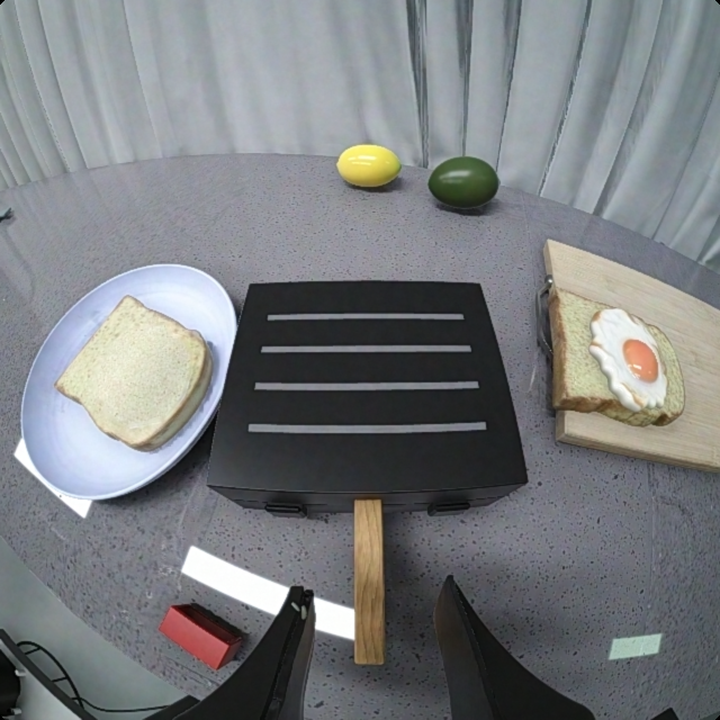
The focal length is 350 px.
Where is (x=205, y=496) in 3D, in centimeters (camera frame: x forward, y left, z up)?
(20.5, 10.3, -9.1)

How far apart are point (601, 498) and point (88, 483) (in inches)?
14.75

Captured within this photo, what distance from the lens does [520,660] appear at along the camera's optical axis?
0.142 metres

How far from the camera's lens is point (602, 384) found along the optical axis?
21.1 cm

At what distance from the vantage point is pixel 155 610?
15.7cm

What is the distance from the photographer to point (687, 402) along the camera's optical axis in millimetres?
217

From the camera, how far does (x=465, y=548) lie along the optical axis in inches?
7.38

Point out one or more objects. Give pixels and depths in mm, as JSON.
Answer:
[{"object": "bread slice", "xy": [124, 386], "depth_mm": 222}, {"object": "red hollow rectangular block", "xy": [199, 633], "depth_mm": 136}, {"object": "fried egg", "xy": [630, 365], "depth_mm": 208}, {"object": "yellow lemon", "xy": [351, 167], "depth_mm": 376}, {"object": "dark green lime", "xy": [483, 183], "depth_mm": 339}]

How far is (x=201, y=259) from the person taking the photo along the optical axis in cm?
33.7

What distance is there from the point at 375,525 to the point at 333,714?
0.132m

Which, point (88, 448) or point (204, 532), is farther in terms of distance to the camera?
point (88, 448)

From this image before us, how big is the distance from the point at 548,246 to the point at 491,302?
0.112 m

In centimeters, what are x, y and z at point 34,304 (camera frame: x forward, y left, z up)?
(31.4, 43.1, 7.4)

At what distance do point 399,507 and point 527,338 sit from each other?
184 millimetres

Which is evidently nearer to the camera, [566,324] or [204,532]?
[204,532]

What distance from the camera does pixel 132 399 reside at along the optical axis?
0.707 ft

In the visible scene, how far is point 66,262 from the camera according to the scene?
357 millimetres

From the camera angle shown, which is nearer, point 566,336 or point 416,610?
point 416,610
